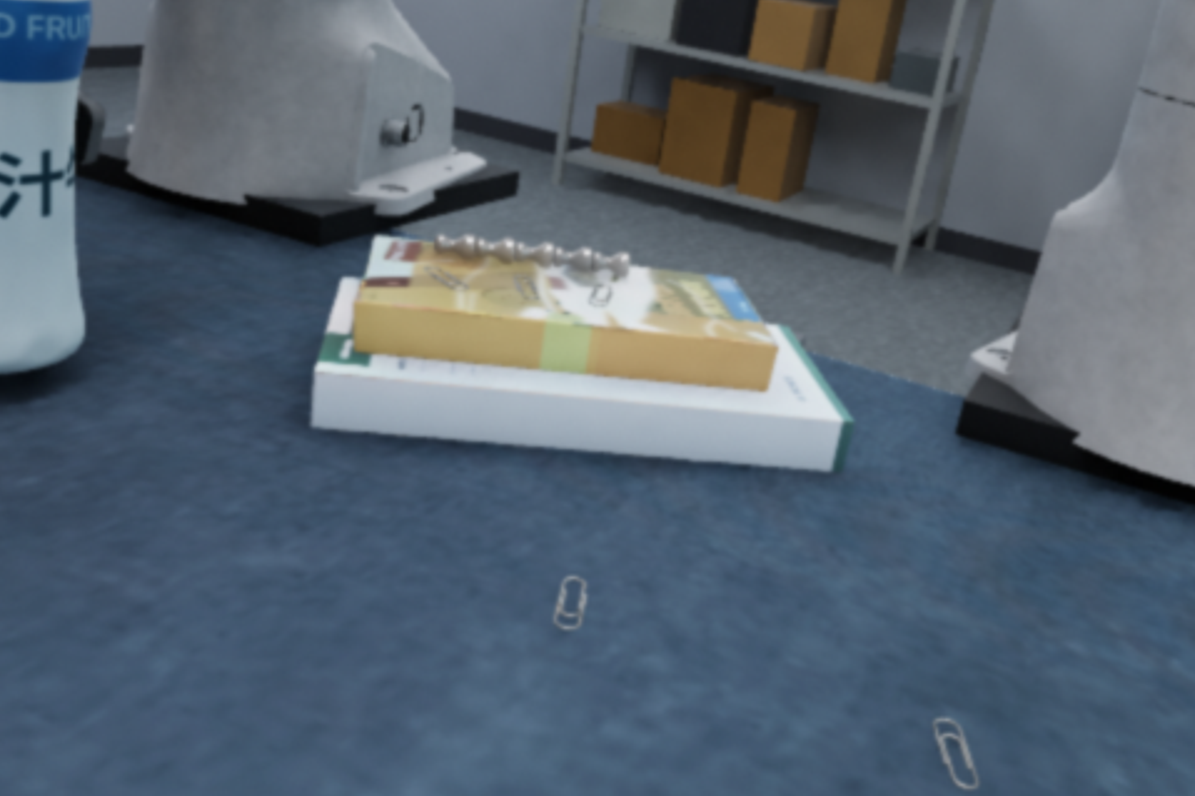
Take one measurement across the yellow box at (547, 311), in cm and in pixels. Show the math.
True size ≈ 15.6 cm
Endpoints: (357, 293), (770, 333)
Apparent size = √((770 − 357)² + (333 − 293)²) = 415 px
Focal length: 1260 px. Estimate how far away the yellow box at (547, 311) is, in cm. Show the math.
Depth = focal length × true size ÷ apparent size = 1260 × 15.6 ÷ 415 = 47.4 cm
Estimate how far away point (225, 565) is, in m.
0.348
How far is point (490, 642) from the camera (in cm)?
33.5
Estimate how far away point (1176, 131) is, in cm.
48.9
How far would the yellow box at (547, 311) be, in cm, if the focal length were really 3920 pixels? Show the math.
Depth = focal length × true size ÷ apparent size = 3920 × 15.6 ÷ 415 = 147.4 cm
